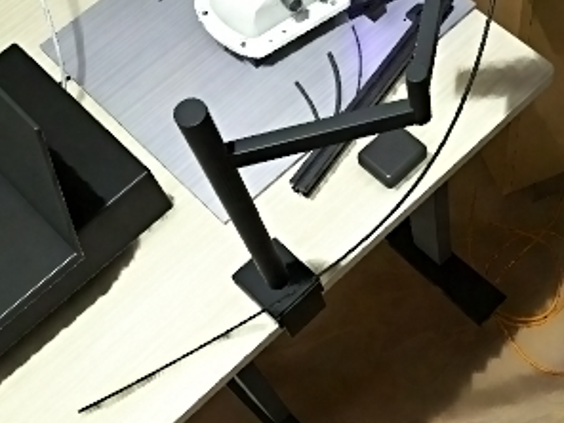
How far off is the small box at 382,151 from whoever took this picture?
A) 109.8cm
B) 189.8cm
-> A
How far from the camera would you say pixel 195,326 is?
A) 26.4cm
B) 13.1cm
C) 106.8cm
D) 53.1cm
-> C
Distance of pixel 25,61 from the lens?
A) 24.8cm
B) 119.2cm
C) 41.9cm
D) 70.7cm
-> B
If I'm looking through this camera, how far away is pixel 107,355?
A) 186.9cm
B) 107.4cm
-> B
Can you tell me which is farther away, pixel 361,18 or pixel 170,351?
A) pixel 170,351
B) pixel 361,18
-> B
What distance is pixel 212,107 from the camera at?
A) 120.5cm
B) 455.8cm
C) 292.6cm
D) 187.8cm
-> A
